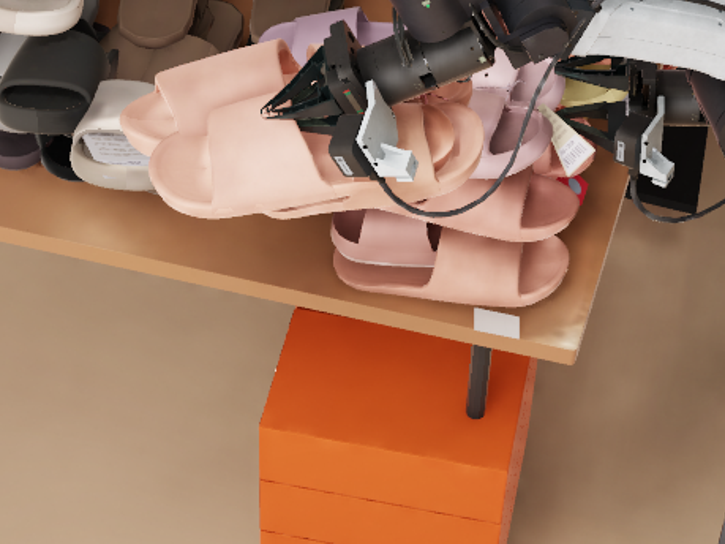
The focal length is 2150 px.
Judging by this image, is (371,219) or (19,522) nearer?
(371,219)

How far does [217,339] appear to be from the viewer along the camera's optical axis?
10.623 ft

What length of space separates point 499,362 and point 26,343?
89.5 centimetres

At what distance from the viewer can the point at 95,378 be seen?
3179 mm

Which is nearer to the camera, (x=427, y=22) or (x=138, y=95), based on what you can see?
(x=427, y=22)

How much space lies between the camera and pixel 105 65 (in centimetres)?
227.5

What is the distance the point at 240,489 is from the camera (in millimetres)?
3051

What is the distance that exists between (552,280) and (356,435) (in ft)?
1.32

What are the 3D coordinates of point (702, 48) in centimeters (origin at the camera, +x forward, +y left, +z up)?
(188.0, -29.6, 19.5)

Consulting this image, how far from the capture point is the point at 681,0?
1.87 m

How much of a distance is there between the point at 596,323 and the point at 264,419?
86.7 centimetres

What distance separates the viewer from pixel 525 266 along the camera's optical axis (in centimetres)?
228.5

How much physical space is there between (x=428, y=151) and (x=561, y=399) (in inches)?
53.13

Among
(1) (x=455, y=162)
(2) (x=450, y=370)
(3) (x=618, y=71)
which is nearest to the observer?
(1) (x=455, y=162)

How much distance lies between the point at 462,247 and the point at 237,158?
0.44 meters

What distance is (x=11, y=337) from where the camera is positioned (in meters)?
3.23

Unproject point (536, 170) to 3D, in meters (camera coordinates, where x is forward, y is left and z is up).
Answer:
(2.245, -0.181, 0.106)

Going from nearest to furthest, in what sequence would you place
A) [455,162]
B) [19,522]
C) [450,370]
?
[455,162], [450,370], [19,522]

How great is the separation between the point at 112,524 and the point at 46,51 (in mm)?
956

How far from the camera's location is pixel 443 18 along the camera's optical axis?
69.78 inches

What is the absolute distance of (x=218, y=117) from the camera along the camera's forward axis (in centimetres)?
189.5

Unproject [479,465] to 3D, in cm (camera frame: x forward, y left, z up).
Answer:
(252.5, -13.7, -22.6)

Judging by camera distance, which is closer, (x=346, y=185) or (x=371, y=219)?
(x=346, y=185)
